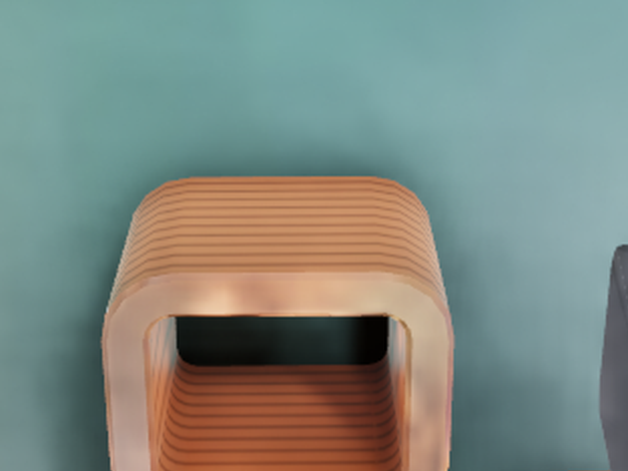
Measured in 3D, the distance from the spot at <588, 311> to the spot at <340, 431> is 1.2 inches.
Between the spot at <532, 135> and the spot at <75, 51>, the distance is 1.8 inches.
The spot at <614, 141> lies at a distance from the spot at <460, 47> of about 0.7 inches.
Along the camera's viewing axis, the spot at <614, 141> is 5.2 inches out.
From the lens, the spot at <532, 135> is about 5.2 inches away.
